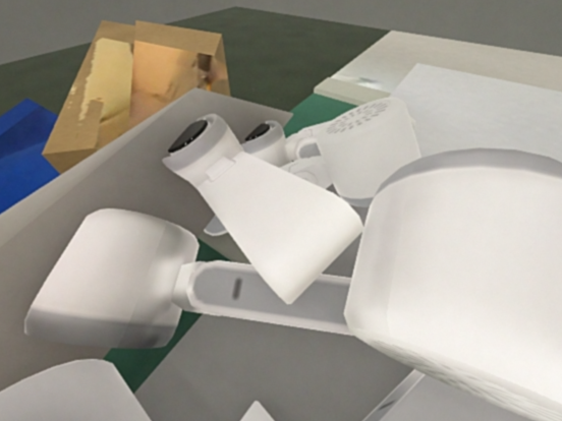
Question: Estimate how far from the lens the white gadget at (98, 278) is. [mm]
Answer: Roughly 88 mm from the viewpoint.

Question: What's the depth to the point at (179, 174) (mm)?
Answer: Roughly 153 mm from the viewpoint.

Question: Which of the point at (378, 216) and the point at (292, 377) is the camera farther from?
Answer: The point at (292, 377).

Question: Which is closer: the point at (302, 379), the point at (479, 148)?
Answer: The point at (479, 148) is closest.

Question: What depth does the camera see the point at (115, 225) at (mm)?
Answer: Its depth is about 98 mm.

